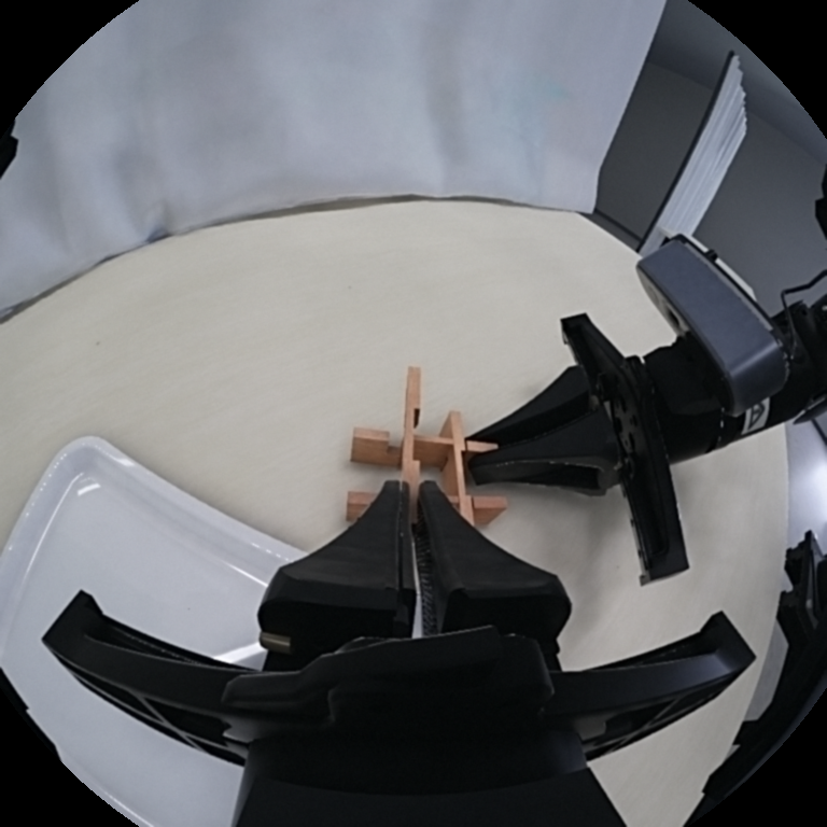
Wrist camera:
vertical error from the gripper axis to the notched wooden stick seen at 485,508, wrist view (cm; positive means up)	-2
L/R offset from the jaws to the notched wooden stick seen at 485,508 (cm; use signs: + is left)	-4
